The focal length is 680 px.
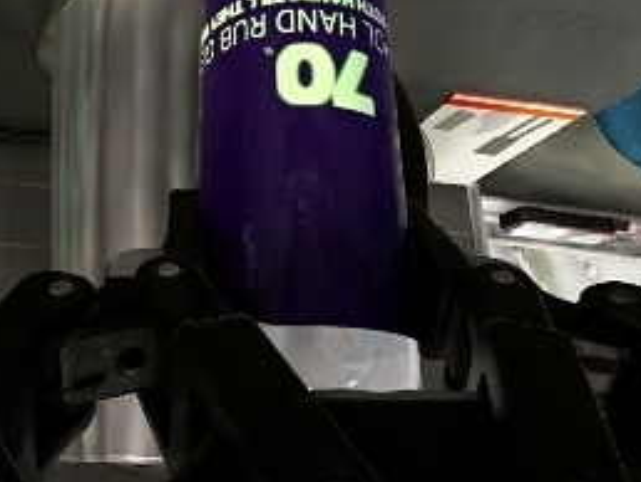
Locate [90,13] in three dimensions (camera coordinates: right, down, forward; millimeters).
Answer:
(-107, -106, 295)

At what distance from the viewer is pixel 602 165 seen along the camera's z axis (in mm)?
1016

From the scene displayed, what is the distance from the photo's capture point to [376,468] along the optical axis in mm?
88

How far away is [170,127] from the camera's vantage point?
0.272 meters

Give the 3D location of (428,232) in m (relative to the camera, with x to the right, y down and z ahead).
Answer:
(0.021, -0.002, 0.152)

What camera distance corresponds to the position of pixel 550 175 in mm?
967

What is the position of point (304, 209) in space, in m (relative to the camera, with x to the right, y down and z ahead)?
(-0.004, -0.006, 0.133)

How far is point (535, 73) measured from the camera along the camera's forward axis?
470mm

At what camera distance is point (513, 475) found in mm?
86

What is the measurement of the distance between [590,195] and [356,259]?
3.017 feet

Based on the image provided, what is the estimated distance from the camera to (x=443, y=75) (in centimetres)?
46.2

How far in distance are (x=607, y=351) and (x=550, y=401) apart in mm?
40

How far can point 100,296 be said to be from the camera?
0.116 m

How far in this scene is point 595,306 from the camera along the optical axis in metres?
0.130
